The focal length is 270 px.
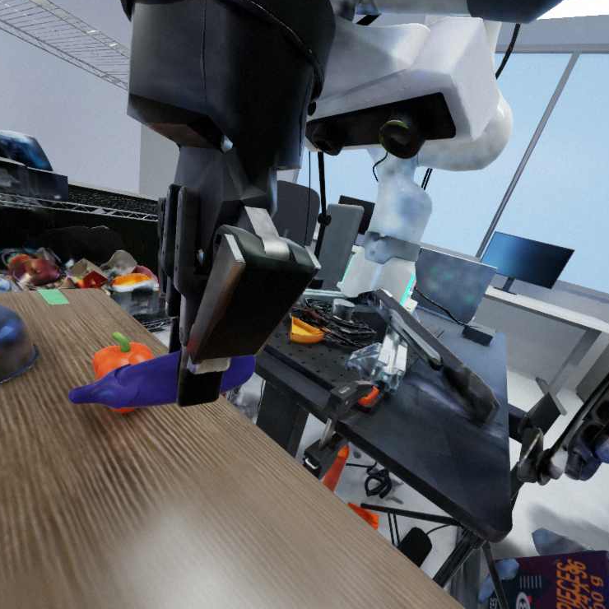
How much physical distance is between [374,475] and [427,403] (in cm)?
88.0

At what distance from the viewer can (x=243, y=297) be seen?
0.287 feet

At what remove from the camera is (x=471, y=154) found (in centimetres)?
46.8

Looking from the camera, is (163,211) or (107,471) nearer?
(163,211)

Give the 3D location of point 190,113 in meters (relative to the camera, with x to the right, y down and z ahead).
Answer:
(-0.036, -0.059, 0.089)

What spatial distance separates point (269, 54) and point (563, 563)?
3.371 feet

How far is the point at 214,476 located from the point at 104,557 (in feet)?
0.250

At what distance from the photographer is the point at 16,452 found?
0.191 metres

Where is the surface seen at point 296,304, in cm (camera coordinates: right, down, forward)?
(-1.7, 0.5, 59.4)

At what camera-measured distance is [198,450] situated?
0.229 m

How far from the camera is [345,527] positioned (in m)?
0.198

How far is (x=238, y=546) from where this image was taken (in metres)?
0.170

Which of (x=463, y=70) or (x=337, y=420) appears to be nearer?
(x=463, y=70)

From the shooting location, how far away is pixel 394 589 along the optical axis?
0.551 feet

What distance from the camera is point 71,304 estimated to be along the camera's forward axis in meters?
0.405

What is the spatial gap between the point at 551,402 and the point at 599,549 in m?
1.269

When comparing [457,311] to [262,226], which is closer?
[262,226]
